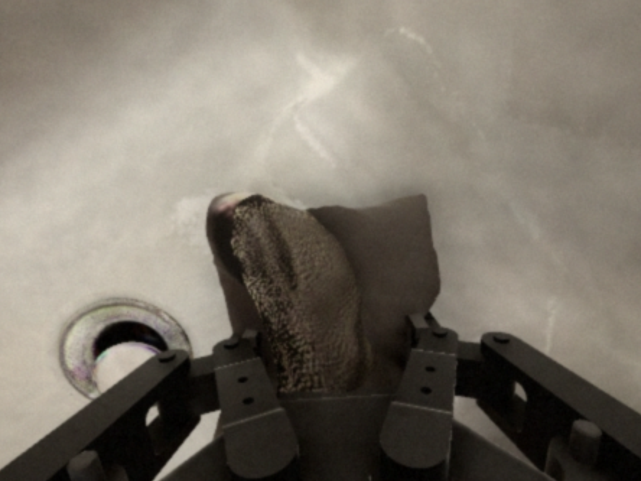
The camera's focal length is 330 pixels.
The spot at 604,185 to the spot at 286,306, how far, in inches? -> roughly 4.2 inches
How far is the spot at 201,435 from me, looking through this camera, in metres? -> roughly 0.192 metres
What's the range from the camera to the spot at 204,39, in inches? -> roughly 5.3 inches
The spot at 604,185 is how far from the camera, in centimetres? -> roughly 9.3 centimetres
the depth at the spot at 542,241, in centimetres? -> roughly 13.5 centimetres
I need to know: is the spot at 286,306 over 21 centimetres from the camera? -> no
